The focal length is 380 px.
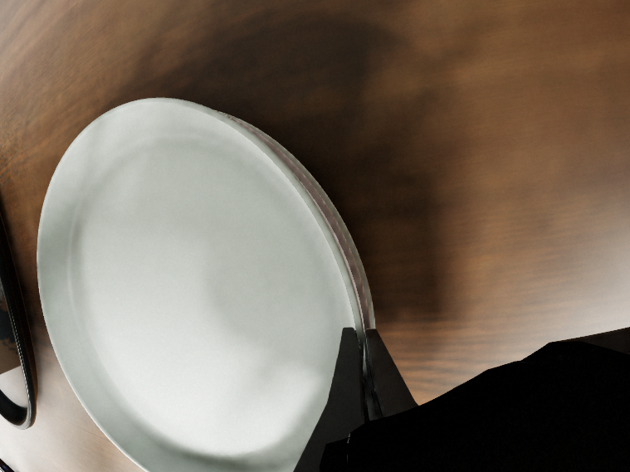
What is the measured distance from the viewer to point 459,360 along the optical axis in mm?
143

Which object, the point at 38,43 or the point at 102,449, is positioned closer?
the point at 38,43

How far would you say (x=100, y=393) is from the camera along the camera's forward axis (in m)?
0.181

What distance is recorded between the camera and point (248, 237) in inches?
5.49

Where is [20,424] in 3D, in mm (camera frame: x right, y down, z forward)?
(-349, 228, 311)

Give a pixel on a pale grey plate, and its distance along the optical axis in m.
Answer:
(201, 352), 0.156 m

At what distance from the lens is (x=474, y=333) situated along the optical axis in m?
0.139

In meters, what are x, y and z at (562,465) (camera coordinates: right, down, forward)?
(0.013, 0.013, 0.015)

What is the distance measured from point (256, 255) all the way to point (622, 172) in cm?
14.4

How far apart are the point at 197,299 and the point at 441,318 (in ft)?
0.329

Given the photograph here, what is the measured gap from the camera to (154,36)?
6.76 inches

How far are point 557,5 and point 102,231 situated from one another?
0.230 m

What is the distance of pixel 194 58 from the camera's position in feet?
0.539

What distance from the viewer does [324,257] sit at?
0.423 ft

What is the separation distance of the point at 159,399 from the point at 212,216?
0.105 meters

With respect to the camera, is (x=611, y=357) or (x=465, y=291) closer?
(x=611, y=357)

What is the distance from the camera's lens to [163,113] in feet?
0.438
